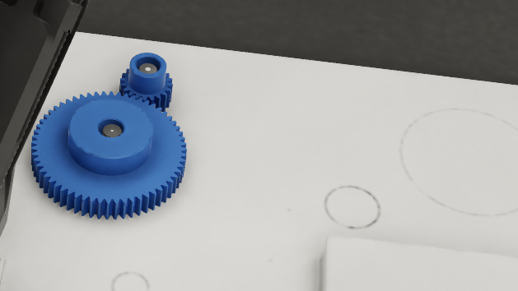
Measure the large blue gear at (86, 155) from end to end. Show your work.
Physical size ≈ 6.2 cm
Edge pixels: (31, 155), (186, 155)
Size in the image = 186 - 31 = 155 px
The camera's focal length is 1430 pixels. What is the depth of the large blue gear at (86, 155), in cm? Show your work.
Depth = focal length · physical size / size in the image = 1430 · 6.2 / 155 = 57.2 cm
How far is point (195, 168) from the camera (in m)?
0.589
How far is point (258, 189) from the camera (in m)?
0.585
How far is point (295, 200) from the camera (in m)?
0.582
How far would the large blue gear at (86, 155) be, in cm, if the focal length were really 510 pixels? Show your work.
Depth = focal length · physical size / size in the image = 510 · 6.2 / 155 = 20.4 cm
